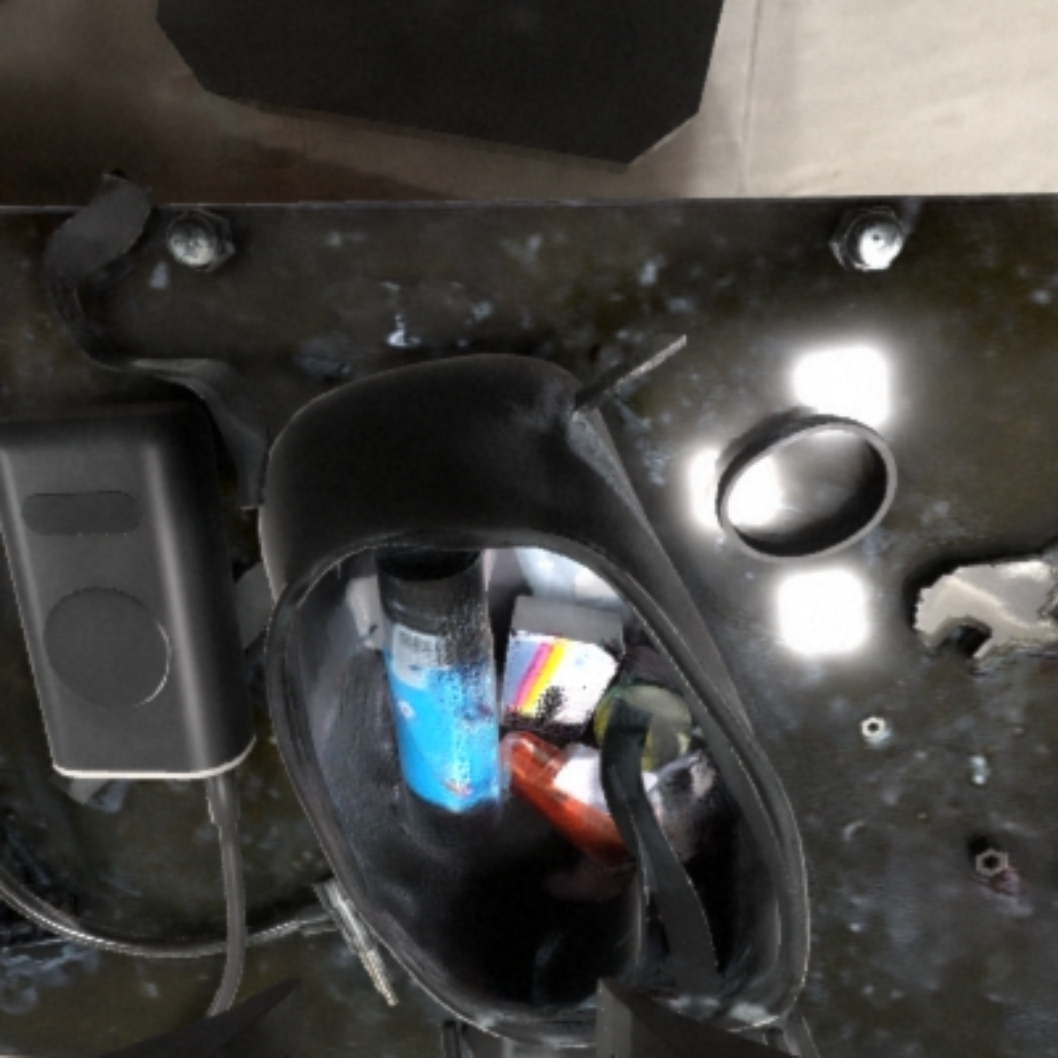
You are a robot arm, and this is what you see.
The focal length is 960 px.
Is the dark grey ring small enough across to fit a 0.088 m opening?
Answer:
Yes
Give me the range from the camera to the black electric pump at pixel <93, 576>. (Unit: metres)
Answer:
The camera is 0.337 m from the black electric pump at pixel <93, 576>.
